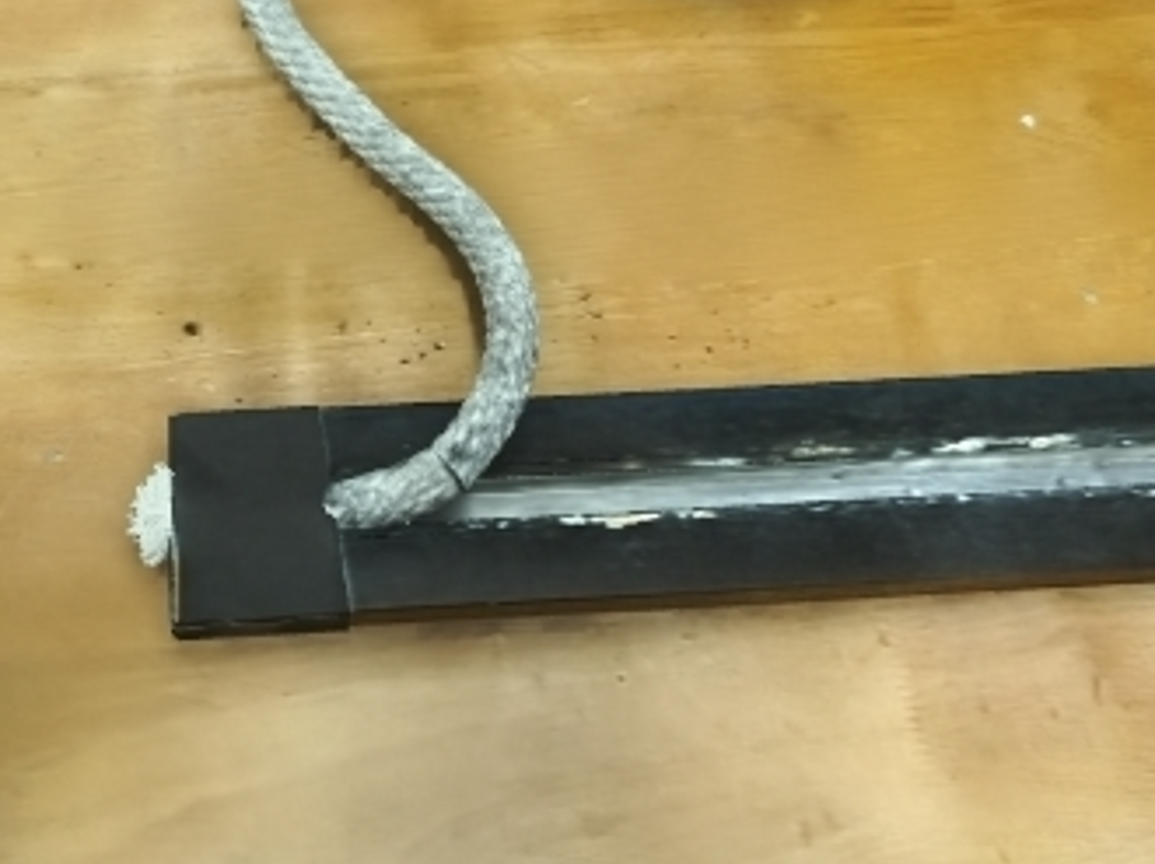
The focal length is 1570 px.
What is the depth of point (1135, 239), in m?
0.556
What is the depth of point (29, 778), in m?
0.452
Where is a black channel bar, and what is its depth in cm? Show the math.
Pixel: (841, 480)
Opposite edges: (793, 384), (804, 604)
Apparent size = √((804 - 793)² + (604 - 384)²) = 220 px
Physical size ≈ 7.0 cm
Distance from the camera = focal length · physical size / apparent size = 1570 · 7.0 / 220 = 50.0 cm
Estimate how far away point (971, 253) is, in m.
0.552
